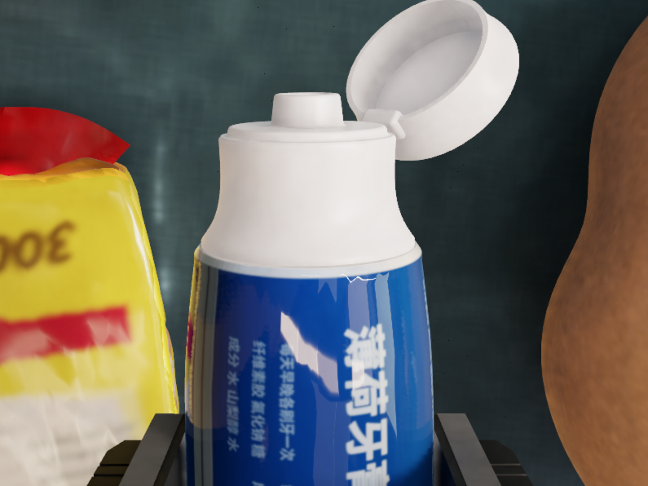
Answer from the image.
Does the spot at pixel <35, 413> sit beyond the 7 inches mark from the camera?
Yes.
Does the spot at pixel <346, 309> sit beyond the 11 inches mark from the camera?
No.
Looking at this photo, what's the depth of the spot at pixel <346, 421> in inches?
5.3 inches.
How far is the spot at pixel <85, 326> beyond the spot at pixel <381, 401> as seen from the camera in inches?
4.4 inches.
